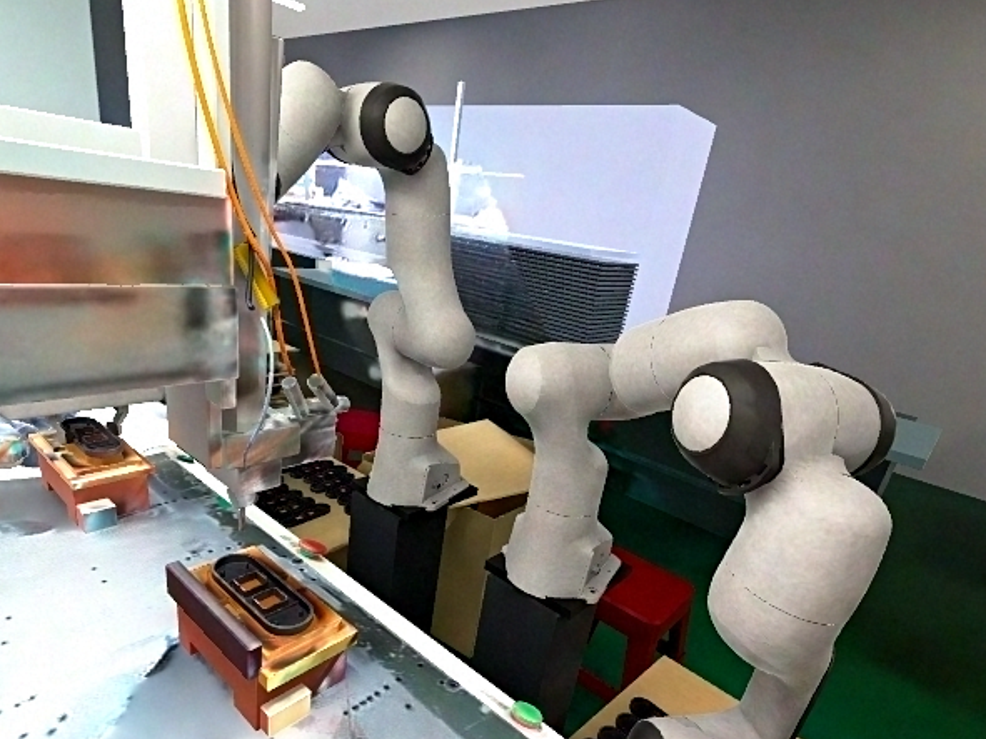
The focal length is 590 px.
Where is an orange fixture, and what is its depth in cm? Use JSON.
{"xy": [284, 669], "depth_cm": 50.0}
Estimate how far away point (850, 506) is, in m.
0.471
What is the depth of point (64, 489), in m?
0.787
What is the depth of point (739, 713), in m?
0.675
